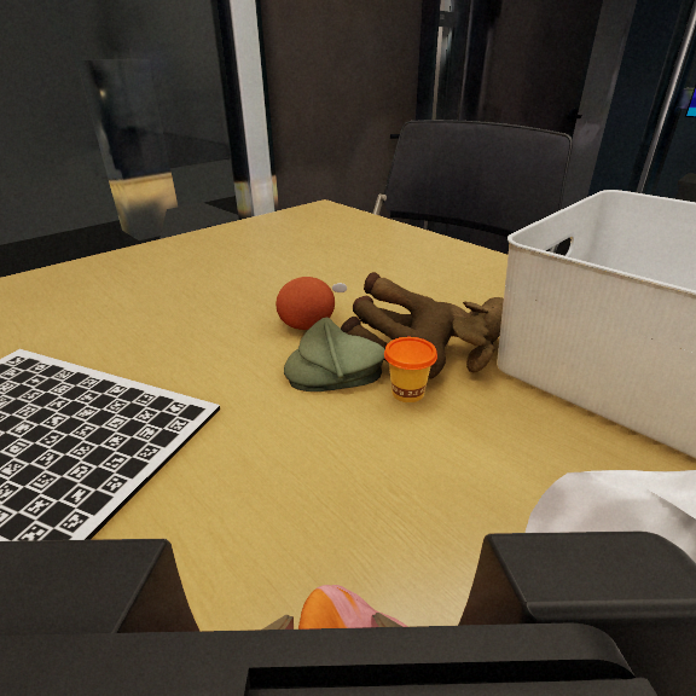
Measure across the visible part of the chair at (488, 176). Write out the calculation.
Real size ~ 47.9 cm
Opposite edges: (392, 160), (564, 189)
Size in pixels = sqrt((564 - 392)**2 + (189 - 160)**2) = 174 px
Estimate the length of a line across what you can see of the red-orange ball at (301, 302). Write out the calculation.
Real size ~ 7.9 cm
Opposite edges: (276, 297), (334, 309)
Size in pixels = sqrt((334 - 276)**2 + (309 - 297)**2) = 59 px
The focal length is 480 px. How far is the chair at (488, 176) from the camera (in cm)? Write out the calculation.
Distance = focal length * real size / size in pixels = 480 * 47.9 / 174 = 132.1 cm
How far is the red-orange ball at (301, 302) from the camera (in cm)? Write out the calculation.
Distance = focal length * real size / size in pixels = 480 * 7.9 / 59 = 64.3 cm
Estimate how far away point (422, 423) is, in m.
0.496
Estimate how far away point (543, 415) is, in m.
0.506
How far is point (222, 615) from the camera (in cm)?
33.0
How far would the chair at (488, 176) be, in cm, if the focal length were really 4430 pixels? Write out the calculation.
Distance = focal length * real size / size in pixels = 4430 * 47.9 / 174 = 1219.5 cm
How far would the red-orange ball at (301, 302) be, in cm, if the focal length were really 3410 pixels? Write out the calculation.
Distance = focal length * real size / size in pixels = 3410 * 7.9 / 59 = 456.6 cm
